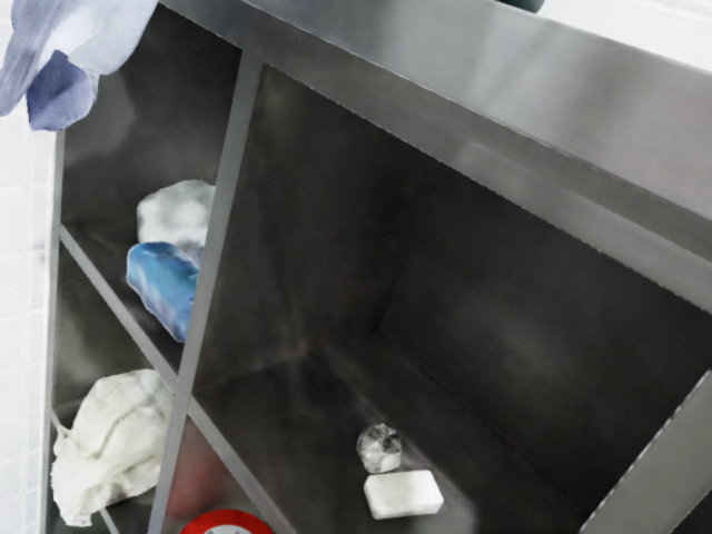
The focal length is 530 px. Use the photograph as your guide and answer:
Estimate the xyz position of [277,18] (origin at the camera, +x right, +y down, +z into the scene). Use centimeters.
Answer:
(-3.8, -12.1, 25.9)

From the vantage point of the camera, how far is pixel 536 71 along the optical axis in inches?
6.70

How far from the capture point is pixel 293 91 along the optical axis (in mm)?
294

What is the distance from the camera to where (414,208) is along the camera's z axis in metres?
0.446

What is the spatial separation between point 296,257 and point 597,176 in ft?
0.786

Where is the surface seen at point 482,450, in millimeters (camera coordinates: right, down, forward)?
(99, 144, 420)

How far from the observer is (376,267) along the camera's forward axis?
0.456 metres

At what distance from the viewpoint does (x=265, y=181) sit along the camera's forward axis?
0.317 m

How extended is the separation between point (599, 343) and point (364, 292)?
0.189 meters

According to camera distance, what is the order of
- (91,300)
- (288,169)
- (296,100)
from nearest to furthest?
(296,100), (288,169), (91,300)

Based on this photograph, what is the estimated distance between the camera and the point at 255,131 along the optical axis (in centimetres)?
29.2

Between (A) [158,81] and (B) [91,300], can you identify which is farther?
(B) [91,300]

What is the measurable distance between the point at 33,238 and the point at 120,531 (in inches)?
11.94

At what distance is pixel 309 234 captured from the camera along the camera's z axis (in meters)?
0.371

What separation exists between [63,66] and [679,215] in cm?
29.0

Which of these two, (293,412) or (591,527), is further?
(293,412)

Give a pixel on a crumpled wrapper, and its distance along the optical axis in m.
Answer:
[373, 443], 0.377 m

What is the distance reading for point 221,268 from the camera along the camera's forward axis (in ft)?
1.087
